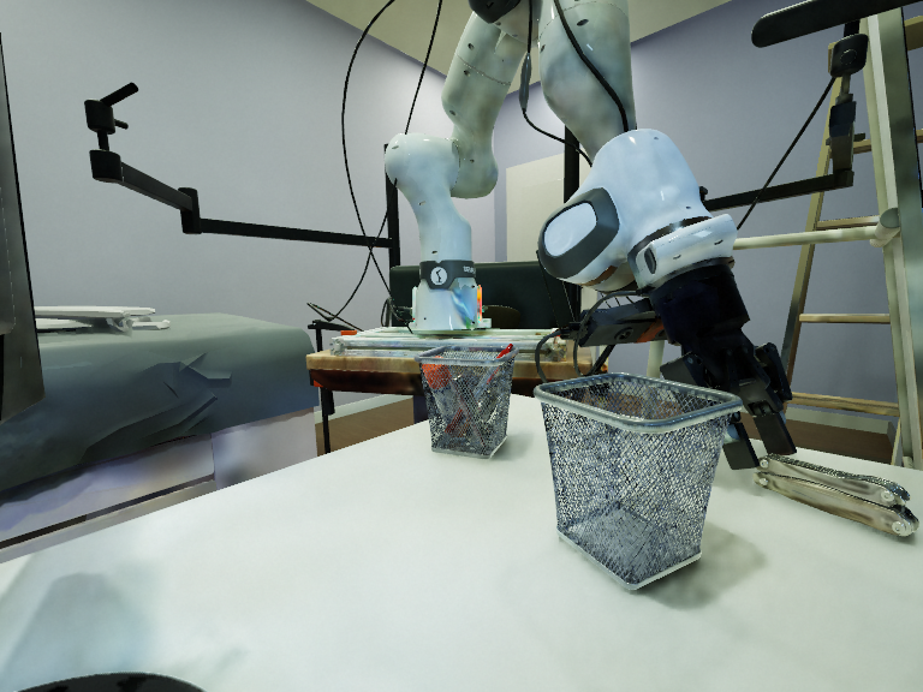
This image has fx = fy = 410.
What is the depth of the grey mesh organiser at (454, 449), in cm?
49.8
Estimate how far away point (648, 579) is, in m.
0.241
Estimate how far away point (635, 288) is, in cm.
53.8
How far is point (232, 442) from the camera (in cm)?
151.8
